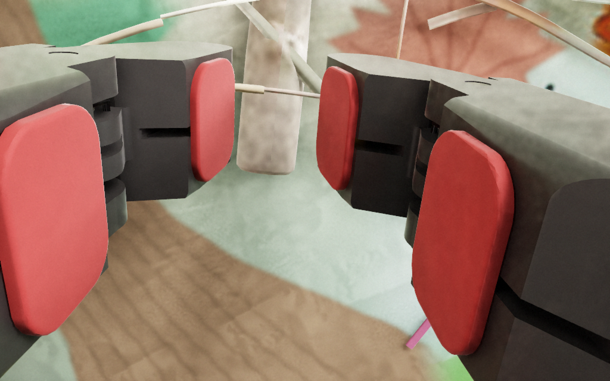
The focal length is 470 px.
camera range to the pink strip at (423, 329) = 23.3 centimeters
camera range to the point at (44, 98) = 7.2 centimeters
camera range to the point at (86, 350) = 23.3 centimeters
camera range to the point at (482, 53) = 20.8 centimeters
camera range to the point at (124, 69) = 11.5 centimeters
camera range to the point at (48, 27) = 20.1 centimeters
